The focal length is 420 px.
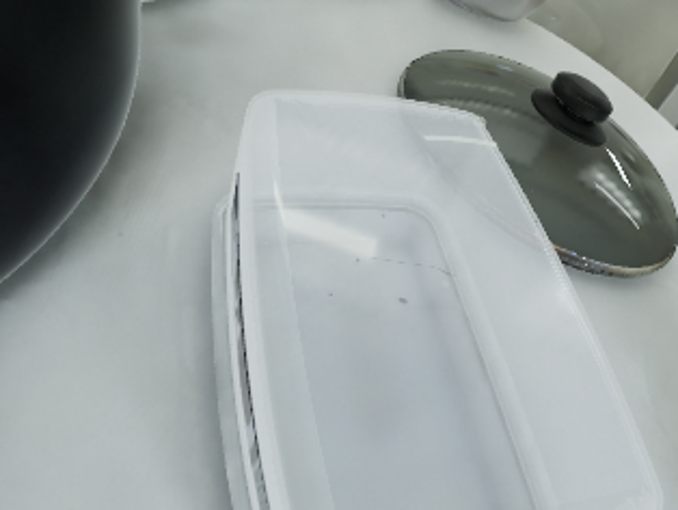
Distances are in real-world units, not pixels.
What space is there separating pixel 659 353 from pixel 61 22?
0.30m

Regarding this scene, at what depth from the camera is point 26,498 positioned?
0.10m

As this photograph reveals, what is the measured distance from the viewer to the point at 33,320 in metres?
0.13

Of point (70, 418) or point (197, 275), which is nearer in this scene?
point (70, 418)

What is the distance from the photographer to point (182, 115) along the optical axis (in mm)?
214

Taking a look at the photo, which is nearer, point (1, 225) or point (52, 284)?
point (1, 225)

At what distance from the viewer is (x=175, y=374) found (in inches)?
5.35

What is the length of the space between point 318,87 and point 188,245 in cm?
14.3

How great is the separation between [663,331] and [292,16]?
36.1cm

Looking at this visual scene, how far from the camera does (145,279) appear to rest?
0.506ft

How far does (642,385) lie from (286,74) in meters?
0.28

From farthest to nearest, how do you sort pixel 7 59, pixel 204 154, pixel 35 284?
pixel 204 154 → pixel 35 284 → pixel 7 59

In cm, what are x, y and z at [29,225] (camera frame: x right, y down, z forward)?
(-10.9, -0.9, 12.1)

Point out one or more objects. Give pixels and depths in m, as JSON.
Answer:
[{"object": "translucent plastic tray", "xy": [232, 470], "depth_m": 0.102}, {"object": "clear plastic container", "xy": [391, 491], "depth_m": 0.057}]

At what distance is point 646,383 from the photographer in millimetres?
168

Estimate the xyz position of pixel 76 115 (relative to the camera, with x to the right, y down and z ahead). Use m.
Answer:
(-0.091, -0.045, 0.121)

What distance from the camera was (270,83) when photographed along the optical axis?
0.25 meters

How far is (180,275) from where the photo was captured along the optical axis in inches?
6.26
